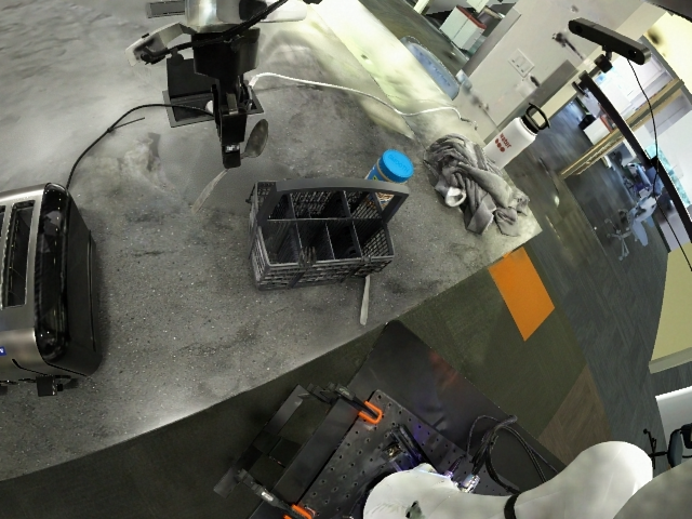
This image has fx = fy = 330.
### Range to the white power cable at <255, 78>?
73.5cm

### Is the grey cutlery basket at <334, 227> farther from the camera than the grey cloth at <463, 184>, or is it the other way around?
The grey cloth

### what is distance of the silver spoon at <262, 127> to the camera
39.1cm

### I need to know if the white water bottle at <511, 141> is closer than 200cm to the camera. Return a boolean.
True

### What's the depth to the surface at <129, 35>?
67.9cm

